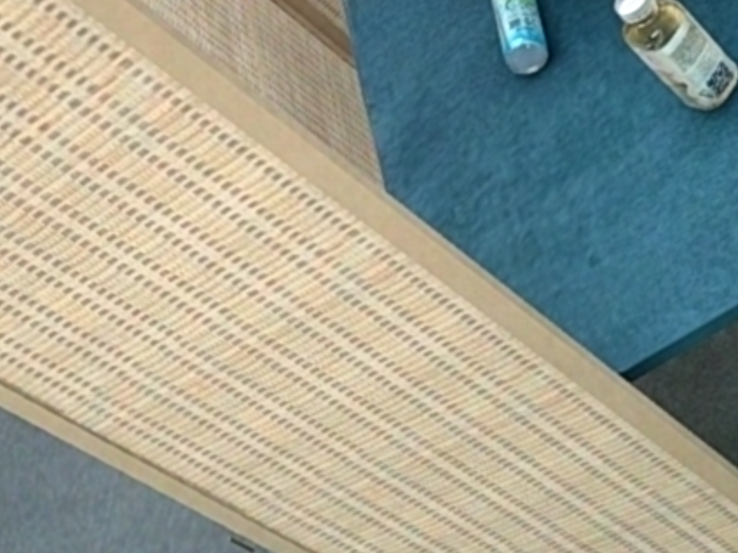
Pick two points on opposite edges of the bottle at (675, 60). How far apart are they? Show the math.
Physical size ≈ 6.7 cm
Edge pixels: (659, 76), (704, 33)
Size in pixels = √((704 - 659)² + (76 - 33)²) = 62 px
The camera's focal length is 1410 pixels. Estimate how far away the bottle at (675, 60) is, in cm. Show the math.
Distance from the camera = focal length × physical size / size in pixels = 1410 × 6.7 / 62 = 152.4 cm
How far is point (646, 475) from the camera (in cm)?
158.3
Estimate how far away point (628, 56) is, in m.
1.778
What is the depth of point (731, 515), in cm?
164.6
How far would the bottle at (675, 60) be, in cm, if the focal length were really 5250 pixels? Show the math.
Distance from the camera = focal length × physical size / size in pixels = 5250 × 6.7 / 62 = 567.3 cm
